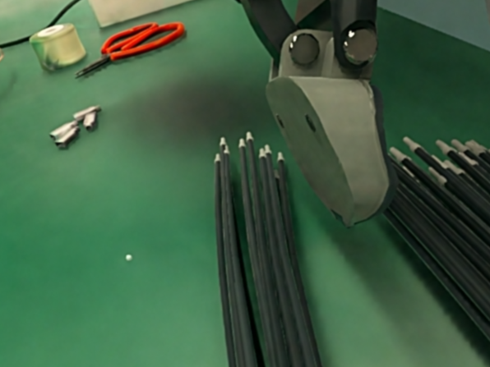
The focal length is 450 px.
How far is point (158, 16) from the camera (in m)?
0.53
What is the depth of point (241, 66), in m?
0.34
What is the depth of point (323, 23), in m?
0.12
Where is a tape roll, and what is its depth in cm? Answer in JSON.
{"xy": [50, 46], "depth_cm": 43.7}
